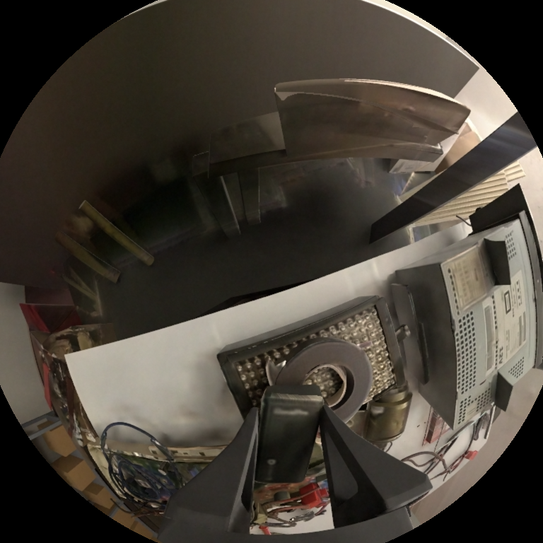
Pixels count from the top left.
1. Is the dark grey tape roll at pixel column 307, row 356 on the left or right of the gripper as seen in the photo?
right
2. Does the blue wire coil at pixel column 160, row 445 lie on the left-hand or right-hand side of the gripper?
left
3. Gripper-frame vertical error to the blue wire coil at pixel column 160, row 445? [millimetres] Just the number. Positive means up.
-119
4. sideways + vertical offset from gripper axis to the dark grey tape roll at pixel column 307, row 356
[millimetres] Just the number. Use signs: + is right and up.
14, 19
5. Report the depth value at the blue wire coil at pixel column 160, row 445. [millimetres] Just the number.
142
